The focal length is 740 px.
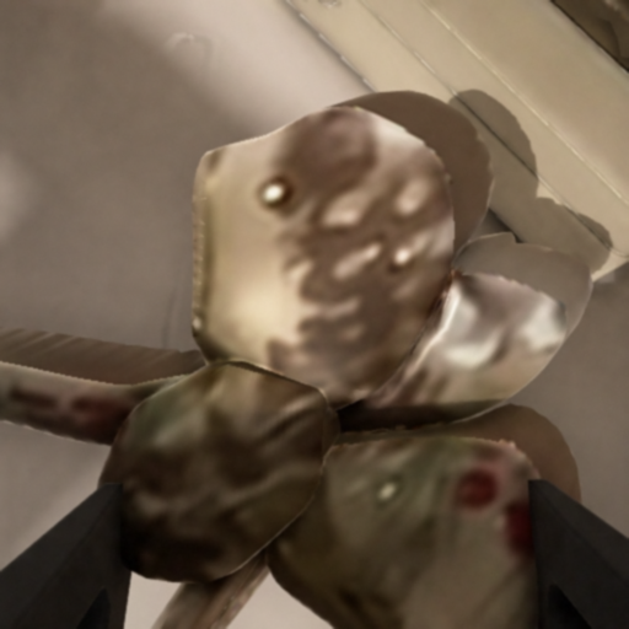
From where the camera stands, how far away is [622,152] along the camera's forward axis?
144mm

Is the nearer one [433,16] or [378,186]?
[378,186]

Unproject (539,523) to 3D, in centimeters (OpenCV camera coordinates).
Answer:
(3.1, 2.9, 10.3)

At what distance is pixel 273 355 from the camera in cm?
11.0

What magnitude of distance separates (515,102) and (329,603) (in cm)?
10.2

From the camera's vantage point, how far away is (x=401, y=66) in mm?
177

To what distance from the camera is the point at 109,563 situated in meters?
0.100

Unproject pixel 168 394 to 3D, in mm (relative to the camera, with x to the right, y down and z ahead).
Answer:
(-22, 12, 110)

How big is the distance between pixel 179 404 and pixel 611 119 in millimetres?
101

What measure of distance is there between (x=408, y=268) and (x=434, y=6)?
71 mm

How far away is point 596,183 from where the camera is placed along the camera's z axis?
146 mm

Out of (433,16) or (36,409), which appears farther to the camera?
(433,16)

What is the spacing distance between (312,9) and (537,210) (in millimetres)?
79

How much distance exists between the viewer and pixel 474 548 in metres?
0.107

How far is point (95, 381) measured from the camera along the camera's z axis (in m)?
0.110

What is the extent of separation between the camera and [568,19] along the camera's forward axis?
150 millimetres

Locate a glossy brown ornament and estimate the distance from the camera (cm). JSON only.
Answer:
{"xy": [324, 410], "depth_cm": 10.8}
